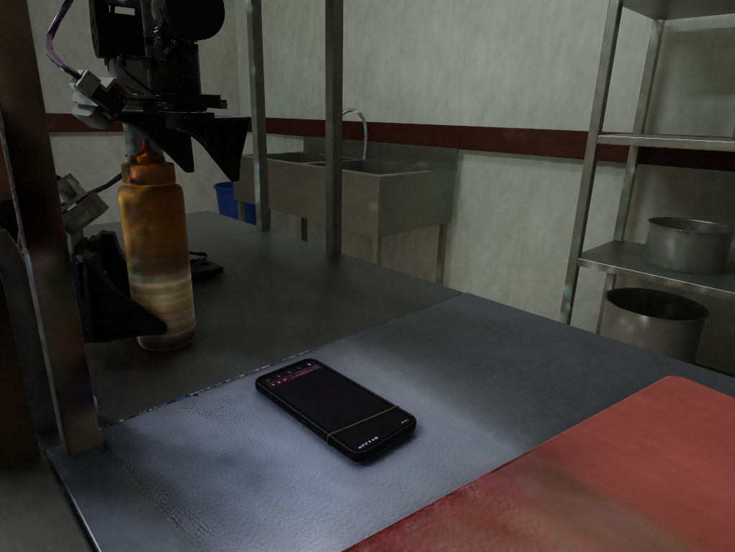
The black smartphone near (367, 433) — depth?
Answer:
Around 441mm.
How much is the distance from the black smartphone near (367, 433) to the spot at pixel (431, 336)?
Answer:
Around 243mm.
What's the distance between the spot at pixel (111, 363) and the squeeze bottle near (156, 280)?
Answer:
Around 109mm, point to point.
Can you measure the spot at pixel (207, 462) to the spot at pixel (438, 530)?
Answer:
roughly 201mm
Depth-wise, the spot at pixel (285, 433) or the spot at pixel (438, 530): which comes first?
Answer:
The spot at pixel (438, 530), by the look of it.
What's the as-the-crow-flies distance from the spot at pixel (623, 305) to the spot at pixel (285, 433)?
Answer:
I'd say 2021mm.
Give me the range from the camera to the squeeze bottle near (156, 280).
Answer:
I'd estimate 574mm.
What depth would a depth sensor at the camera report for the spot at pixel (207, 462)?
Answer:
415mm from the camera.
